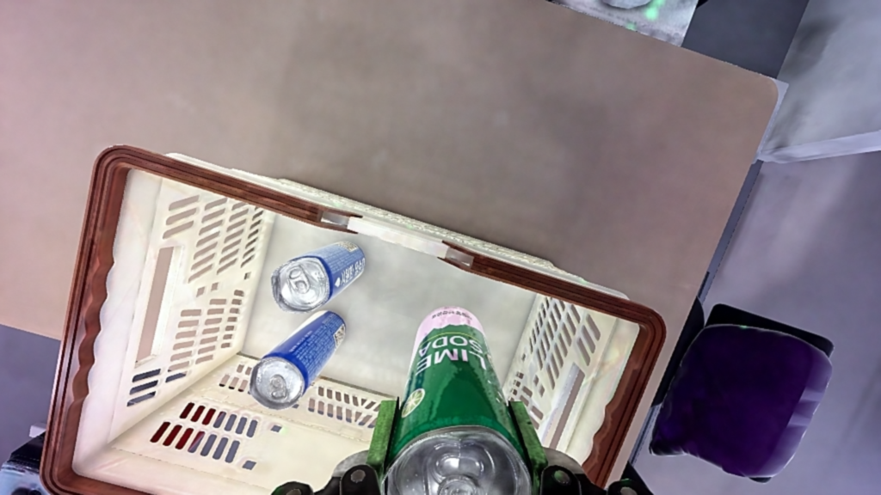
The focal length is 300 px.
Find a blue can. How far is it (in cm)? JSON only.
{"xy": [275, 389], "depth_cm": 28.2}
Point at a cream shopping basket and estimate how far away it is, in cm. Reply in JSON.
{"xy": [114, 455], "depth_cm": 24.3}
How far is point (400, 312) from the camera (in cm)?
40.9
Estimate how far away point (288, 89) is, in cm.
38.0
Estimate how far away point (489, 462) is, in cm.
10.9
